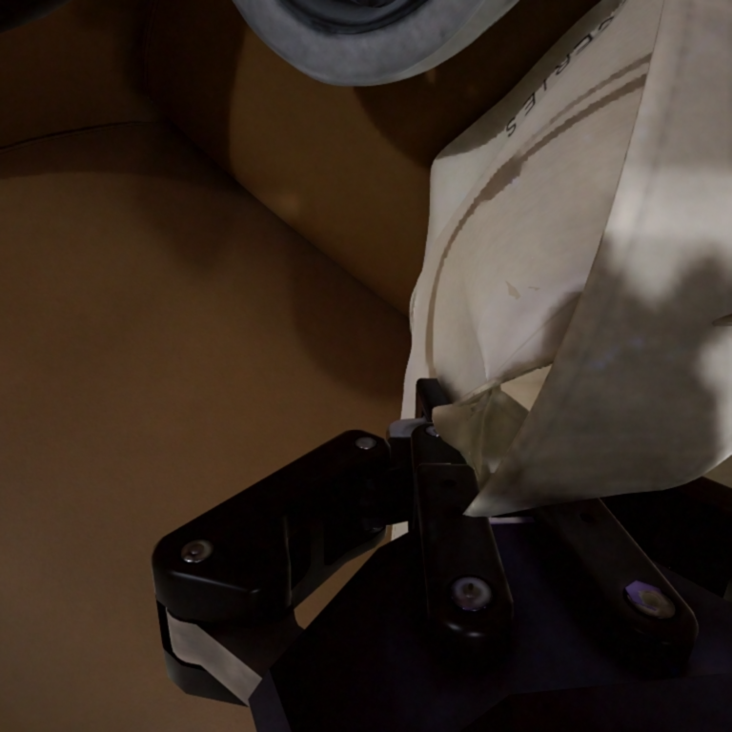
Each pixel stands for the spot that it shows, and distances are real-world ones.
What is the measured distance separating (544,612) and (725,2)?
0.308 feet

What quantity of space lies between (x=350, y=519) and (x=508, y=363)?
0.055 meters

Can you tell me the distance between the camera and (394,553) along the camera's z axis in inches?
3.52

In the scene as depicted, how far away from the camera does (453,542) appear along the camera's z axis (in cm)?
8.1

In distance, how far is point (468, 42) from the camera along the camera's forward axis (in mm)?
251

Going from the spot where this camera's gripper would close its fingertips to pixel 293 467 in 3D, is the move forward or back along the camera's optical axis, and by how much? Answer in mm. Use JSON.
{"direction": "back", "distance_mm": 64}

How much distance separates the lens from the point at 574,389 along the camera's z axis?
0.064 meters

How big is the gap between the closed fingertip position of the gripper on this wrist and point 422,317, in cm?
5.0

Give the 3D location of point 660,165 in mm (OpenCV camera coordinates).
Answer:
(36, -24, 61)

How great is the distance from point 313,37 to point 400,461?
0.242 m

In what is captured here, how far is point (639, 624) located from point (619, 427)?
0.027 metres

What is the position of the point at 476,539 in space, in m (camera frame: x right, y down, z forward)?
(0.018, 0.028, 0.081)

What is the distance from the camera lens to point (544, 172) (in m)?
0.127

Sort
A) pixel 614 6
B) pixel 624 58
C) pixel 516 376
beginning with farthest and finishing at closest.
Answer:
pixel 614 6
pixel 624 58
pixel 516 376

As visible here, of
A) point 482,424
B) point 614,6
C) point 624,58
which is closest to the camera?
point 482,424

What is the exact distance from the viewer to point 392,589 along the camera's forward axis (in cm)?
8.1

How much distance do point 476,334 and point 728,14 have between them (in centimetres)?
6.5

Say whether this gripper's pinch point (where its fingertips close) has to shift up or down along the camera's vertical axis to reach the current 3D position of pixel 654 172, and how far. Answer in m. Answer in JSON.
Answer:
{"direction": "up", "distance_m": 0.037}

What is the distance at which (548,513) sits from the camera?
0.091 meters

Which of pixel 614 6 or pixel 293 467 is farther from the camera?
pixel 614 6

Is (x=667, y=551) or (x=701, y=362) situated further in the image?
(x=667, y=551)

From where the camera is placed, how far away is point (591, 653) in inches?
2.74

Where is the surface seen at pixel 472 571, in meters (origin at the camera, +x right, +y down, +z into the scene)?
(0.016, 0.030, 0.075)

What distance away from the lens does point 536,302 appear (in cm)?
9.4

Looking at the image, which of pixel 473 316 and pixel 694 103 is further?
pixel 473 316

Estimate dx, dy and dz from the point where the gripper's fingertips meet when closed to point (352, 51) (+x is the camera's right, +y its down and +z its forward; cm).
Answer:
(-3.3, -17.4, 8.5)

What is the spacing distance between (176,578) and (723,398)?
0.273 ft
